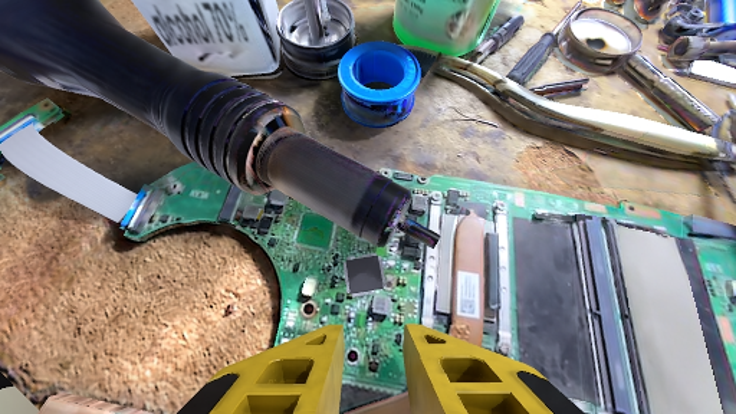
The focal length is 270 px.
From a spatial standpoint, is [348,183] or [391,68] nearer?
[348,183]

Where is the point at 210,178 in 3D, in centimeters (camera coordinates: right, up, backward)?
(-7.4, 1.3, -12.6)

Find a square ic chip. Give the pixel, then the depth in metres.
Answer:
(368, 279), 0.105 metres

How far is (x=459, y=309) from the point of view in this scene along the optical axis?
0.10m

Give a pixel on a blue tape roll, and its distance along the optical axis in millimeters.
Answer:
(383, 66), 143 millimeters

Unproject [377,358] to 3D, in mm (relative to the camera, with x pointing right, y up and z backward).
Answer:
(3, -55, -97)

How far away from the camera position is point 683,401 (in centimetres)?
8.9

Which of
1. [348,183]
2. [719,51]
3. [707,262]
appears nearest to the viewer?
[348,183]

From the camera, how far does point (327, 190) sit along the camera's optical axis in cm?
8.9

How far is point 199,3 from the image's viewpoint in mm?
114

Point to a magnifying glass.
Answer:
[601, 36]

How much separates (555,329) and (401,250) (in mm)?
64

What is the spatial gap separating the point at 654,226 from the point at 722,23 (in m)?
0.15

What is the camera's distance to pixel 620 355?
0.308 ft

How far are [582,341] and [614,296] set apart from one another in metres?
0.02

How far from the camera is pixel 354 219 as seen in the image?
0.289 feet

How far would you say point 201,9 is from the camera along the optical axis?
0.382ft

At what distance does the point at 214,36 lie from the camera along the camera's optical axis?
128 millimetres

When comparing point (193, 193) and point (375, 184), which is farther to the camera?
point (193, 193)

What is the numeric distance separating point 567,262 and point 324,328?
0.10 metres
